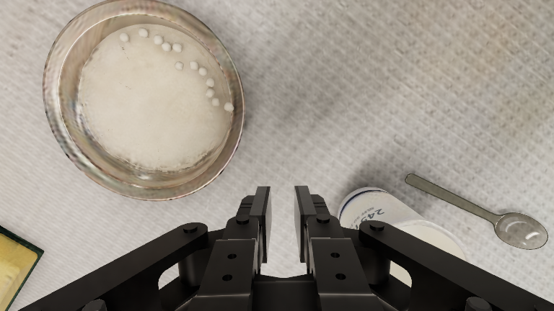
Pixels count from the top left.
the spoon at (x=526, y=230) lateral offset relative to the gripper - Right by 21.4 centimetres
Wrist camera up/down from the gripper's centerline toward the steel bowl at (x=99, y=26) - Up
end effector tip to pixel (x=506, y=35) distance - 21.7 centimetres
